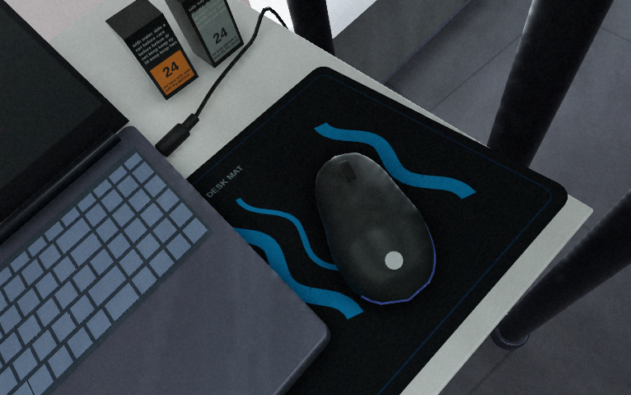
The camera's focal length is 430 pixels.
<question>How far does the camera sit from the black mouse seen at x=388, y=269?</question>
<answer>Approximately 0.239 m.</answer>
<question>Does the black carton seen at x=168, y=72 appear closer to the camera than the spot at x=535, y=163 in this picture? (Y/N)</question>
<answer>Y.</answer>
<question>Which of the spot at x=54, y=324 or the spot at x=586, y=121 is the shorter distance from the camera?</question>
<answer>The spot at x=54, y=324.</answer>
<question>In this image, is the spot at x=217, y=374 over 0.4 m away from the camera? (Y/N)</question>
<answer>N.</answer>
<question>please estimate depth for the spot at x=399, y=178</question>
<answer>Approximately 0.291 m.</answer>
<question>Is the spot at x=451, y=25 nearer the camera than the spot at x=12, y=317 is? (Y/N)</question>
<answer>N.</answer>
